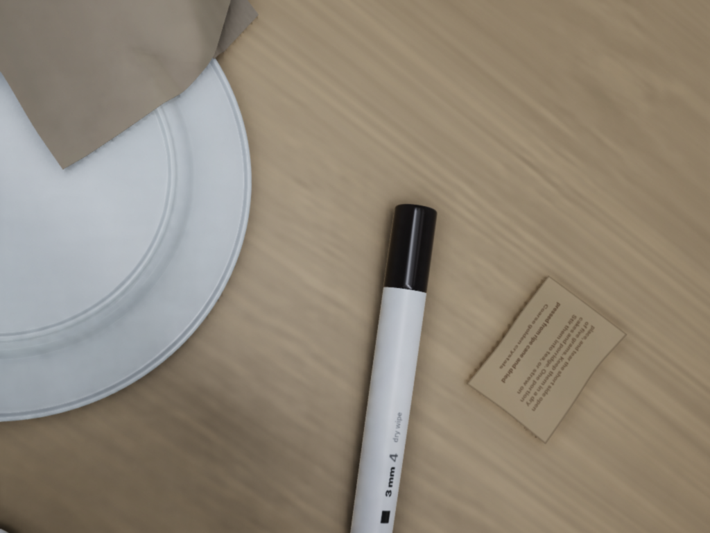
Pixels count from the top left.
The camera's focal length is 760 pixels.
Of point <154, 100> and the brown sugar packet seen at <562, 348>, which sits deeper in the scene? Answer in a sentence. My answer is the brown sugar packet seen at <562, 348>.
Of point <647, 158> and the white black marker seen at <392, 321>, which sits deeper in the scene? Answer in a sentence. My answer is point <647, 158>.
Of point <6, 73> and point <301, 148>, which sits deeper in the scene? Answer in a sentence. My answer is point <301, 148>.
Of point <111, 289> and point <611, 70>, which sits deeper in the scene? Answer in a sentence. My answer is point <611, 70>.
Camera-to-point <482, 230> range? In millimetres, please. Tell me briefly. Roughly 339 mm.
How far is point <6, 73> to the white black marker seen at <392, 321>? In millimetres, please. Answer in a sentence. That's roughly 172 mm.
